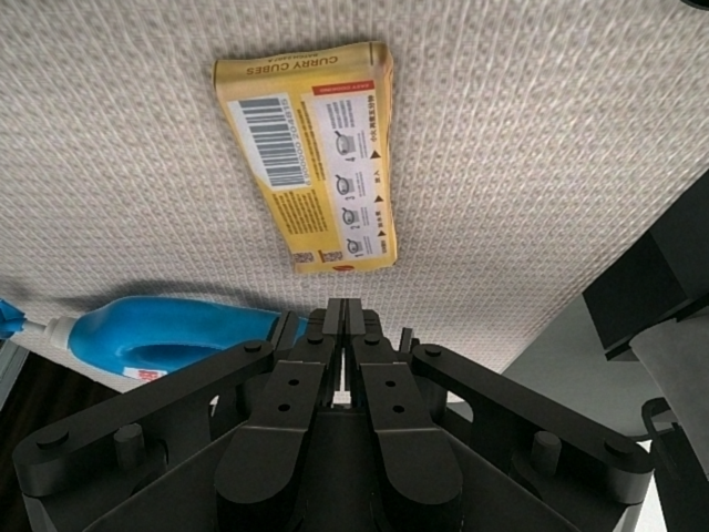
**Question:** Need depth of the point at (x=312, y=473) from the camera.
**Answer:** 7 centimeters

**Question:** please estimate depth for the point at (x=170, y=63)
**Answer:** 17 centimeters

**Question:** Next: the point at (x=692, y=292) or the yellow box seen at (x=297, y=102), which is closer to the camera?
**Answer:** the yellow box seen at (x=297, y=102)

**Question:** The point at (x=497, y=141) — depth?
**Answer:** 20 centimeters

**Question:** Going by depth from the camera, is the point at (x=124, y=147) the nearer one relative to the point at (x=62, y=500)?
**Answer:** no

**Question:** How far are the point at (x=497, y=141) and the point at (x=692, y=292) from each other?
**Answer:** 32 centimeters

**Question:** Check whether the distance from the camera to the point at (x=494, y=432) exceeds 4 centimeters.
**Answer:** yes

